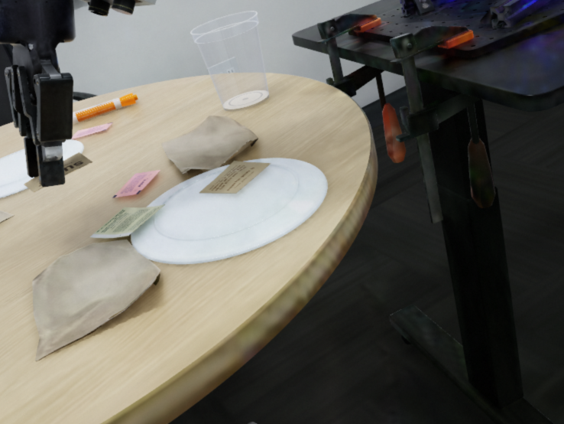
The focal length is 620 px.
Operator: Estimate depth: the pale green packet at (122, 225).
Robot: 23.0 inches.
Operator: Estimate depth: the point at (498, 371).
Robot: 42.3 inches.
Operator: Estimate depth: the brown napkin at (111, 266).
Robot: 20.9 inches.
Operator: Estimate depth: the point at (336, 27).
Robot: 35.6 inches.
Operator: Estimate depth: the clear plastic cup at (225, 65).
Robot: 31.3 inches.
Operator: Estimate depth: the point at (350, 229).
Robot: 20.5 inches.
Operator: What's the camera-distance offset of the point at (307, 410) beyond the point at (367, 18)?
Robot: 15.7 inches.
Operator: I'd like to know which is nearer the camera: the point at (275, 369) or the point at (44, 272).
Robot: The point at (44, 272).
